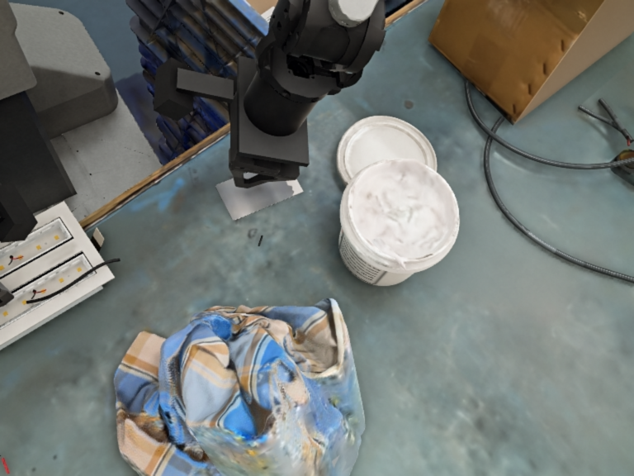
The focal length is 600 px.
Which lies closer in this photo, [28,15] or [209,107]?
[209,107]

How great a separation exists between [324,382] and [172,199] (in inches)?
11.34

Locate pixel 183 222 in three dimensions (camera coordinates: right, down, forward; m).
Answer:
(-0.154, -0.018, 0.690)

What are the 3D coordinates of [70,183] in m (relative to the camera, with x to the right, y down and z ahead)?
(-0.515, -0.115, 1.250)

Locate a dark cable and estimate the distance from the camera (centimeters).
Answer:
(604, 270), 73.5 centimeters

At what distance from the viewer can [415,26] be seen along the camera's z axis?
855 mm

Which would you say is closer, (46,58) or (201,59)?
(201,59)

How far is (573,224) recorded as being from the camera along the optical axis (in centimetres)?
76.4

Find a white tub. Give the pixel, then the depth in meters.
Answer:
(394,216), 0.628 meters

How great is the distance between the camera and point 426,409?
0.65 metres

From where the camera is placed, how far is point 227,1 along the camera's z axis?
847 millimetres

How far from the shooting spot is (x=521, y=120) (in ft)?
2.68

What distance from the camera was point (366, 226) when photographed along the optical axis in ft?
2.04

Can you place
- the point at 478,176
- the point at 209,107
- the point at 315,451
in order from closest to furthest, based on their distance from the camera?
the point at 315,451
the point at 478,176
the point at 209,107

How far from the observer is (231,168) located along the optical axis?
1.768 ft

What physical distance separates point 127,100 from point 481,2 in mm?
1185

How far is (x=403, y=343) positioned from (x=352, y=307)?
6.9cm

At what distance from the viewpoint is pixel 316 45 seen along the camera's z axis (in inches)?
16.75

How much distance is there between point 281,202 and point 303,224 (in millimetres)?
39
